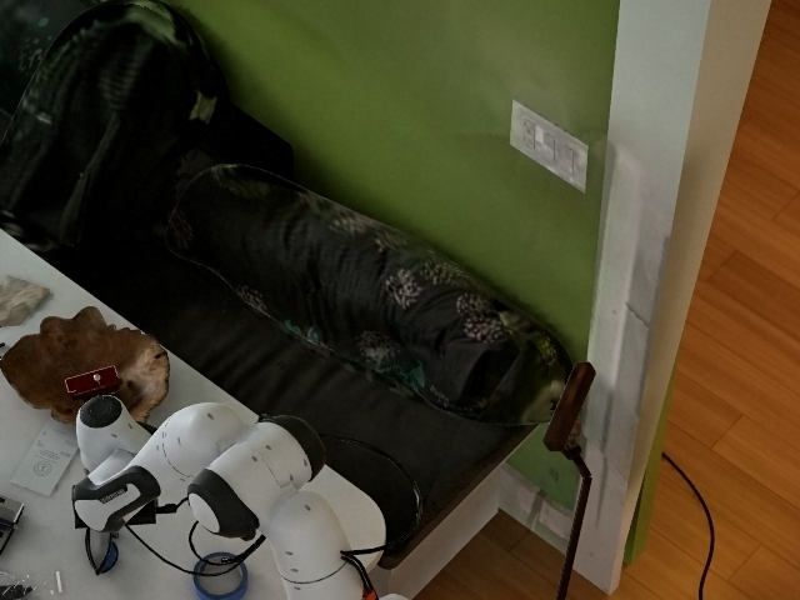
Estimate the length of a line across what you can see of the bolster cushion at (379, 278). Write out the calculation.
Real span ~ 27.4 cm
Edges: (341, 354), (404, 232)
Apparent span = sqrt((404 - 341)**2 + (354 - 232)**2) = 137 px
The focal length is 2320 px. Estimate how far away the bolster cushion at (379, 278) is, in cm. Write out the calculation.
Distance = focal length * real span / apparent span = 2320 * 27.4 / 137 = 464.0 cm
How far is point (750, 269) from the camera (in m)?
5.42
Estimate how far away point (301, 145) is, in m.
4.70
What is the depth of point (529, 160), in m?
4.14
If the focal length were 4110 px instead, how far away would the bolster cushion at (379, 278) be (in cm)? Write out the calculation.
Distance = focal length * real span / apparent span = 4110 * 27.4 / 137 = 822.0 cm
